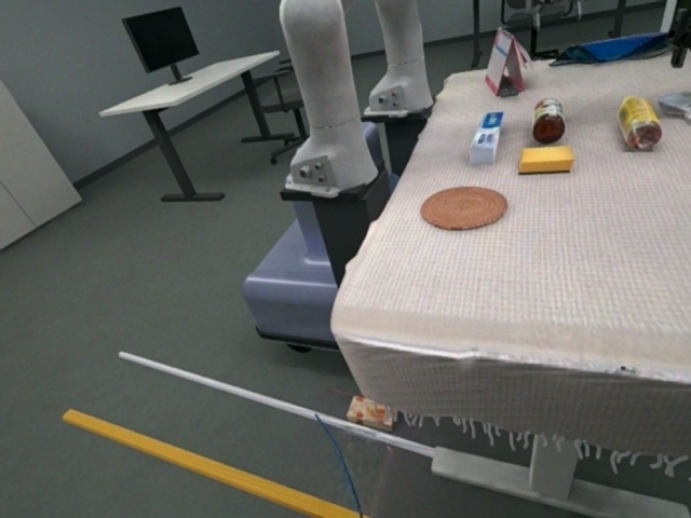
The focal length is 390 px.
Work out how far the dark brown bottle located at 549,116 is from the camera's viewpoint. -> Estimated at 82.9 centimetres.
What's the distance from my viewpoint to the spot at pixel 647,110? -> 76.5 centimetres or so.
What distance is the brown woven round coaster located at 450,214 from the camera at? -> The camera is 70.9 centimetres from the brown woven round coaster located at 450,214.
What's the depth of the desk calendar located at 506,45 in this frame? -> 114.9 centimetres.
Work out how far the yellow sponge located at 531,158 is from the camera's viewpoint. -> I'd estimate 76.8 centimetres.
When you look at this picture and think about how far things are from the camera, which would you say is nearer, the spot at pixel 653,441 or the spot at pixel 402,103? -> The spot at pixel 653,441 is the nearer one.
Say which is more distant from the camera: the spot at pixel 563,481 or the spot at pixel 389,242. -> Farther: the spot at pixel 563,481
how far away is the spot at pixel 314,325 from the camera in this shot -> Estimated at 125.9 centimetres.
